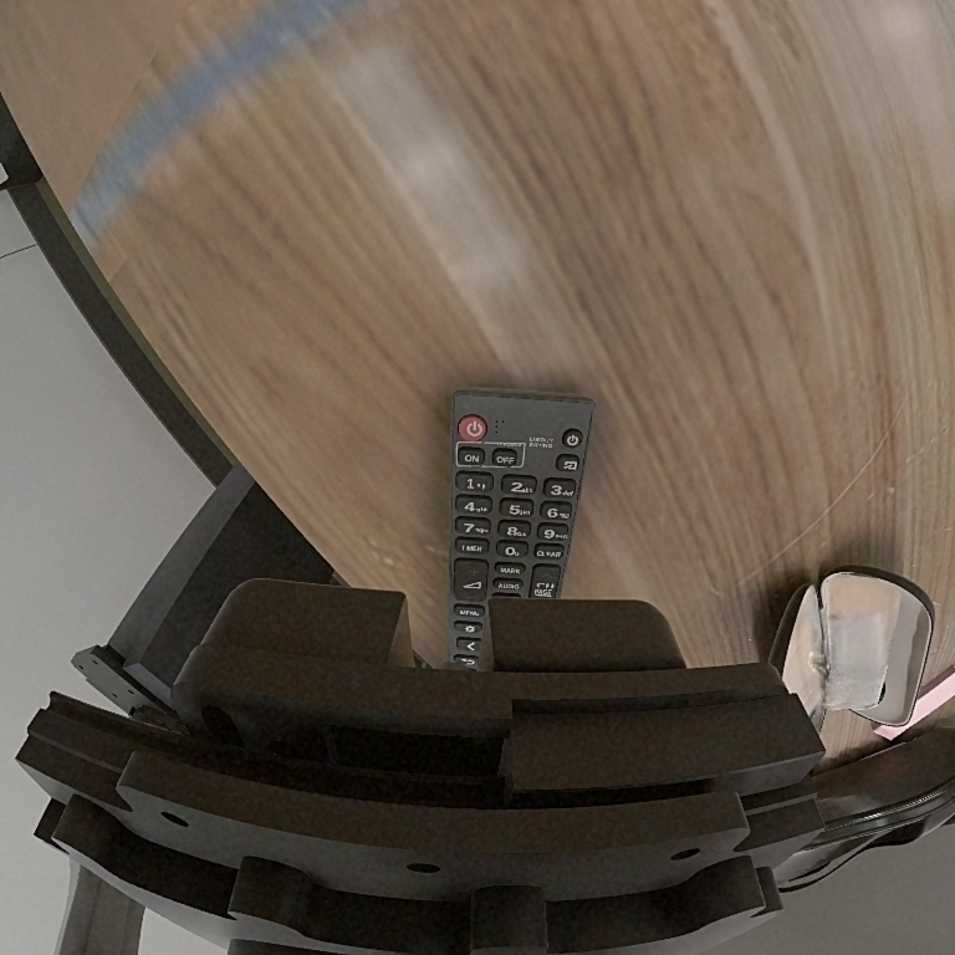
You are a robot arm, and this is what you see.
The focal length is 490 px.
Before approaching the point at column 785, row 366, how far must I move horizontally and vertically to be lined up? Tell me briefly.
11.2 cm right and 9.6 cm up.
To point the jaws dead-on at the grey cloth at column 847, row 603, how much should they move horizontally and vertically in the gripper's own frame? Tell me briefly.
You'd move 18.4 cm right and 1.0 cm down.
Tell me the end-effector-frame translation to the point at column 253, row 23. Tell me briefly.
You'd move 5.8 cm left, 20.5 cm up and 3.4 cm forward.
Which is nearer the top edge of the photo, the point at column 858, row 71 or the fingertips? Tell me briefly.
The point at column 858, row 71 is closer to the top edge than the fingertips.
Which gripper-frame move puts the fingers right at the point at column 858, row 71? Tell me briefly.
Approximately 12.5 cm right, 20.1 cm up and 2.2 cm forward.
